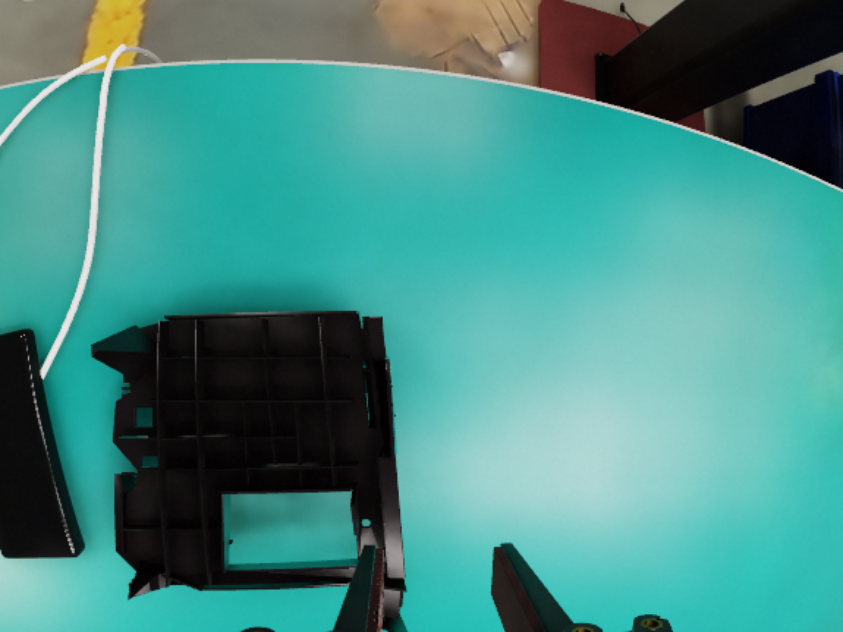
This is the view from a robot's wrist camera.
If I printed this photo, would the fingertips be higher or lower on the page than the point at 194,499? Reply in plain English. The fingertips are lower in the photo.
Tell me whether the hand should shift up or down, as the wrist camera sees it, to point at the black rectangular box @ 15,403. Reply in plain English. Needs to go up.
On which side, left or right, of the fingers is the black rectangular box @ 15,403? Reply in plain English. Going by the photo, left.
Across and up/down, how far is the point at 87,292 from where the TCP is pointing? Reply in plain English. Roughly 21.3 centimeters left and 12.6 centimeters up.
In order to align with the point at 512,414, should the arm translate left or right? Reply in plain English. For the point at 512,414, it's right.
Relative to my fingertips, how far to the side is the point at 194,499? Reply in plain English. For the point at 194,499: 13.5 centimeters left.
